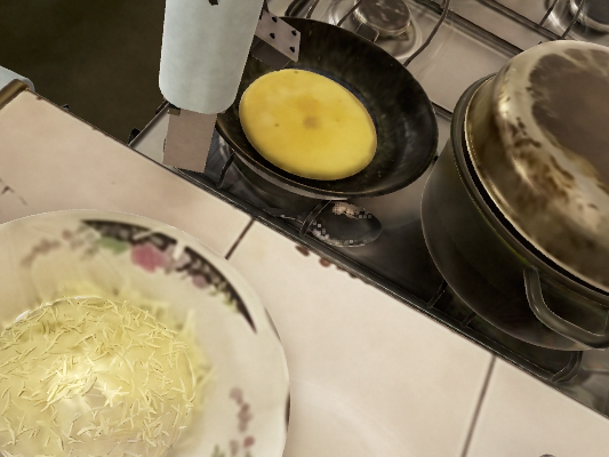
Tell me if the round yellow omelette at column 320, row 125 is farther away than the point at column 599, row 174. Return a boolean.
True
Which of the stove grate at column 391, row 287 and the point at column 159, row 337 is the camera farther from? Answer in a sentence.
Comparing how far the stove grate at column 391, row 287 and the point at column 159, row 337 are from the camera, the farther is the stove grate at column 391, row 287.
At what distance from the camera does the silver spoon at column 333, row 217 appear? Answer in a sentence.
The photo places the silver spoon at column 333, row 217 at a depth of 64.3 centimetres.
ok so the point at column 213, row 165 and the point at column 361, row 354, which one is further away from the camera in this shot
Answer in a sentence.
From the camera's viewpoint, the farther of the point at column 213, row 165 and the point at column 361, row 354 is the point at column 213, row 165.
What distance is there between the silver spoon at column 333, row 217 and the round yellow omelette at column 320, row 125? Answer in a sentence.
The round yellow omelette at column 320, row 125 lies at a distance from the silver spoon at column 333, row 217 of about 8.9 centimetres.
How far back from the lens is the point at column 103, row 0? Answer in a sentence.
From the viewpoint of this photo, the point at column 103, row 0 is 188.8 centimetres away.
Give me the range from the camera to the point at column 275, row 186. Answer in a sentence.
From the lens, the point at column 275, row 186 is about 64.8 centimetres away.
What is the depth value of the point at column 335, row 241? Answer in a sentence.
The photo places the point at column 335, row 241 at a depth of 62.7 centimetres.
